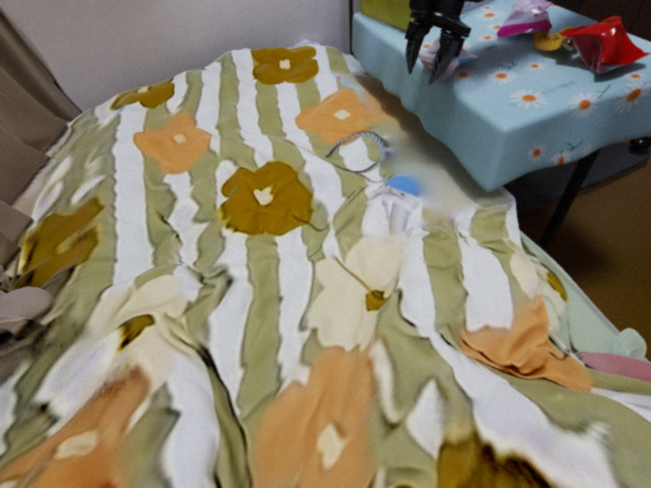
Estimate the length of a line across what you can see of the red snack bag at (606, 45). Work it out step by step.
Real size ≈ 9.1 cm
Opposite edges: (598, 22), (614, 67)
Size in the image = sqrt((614 - 598)^2 + (67 - 22)^2) = 48 px
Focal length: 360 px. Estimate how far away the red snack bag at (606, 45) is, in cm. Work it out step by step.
Depth = focal length * real size / size in the image = 360 * 9.1 / 48 = 68.2 cm
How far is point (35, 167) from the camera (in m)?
1.07
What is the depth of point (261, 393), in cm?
58.4
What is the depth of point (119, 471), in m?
0.46
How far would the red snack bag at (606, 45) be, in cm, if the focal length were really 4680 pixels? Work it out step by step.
Depth = focal length * real size / size in the image = 4680 * 9.1 / 48 = 887.2 cm
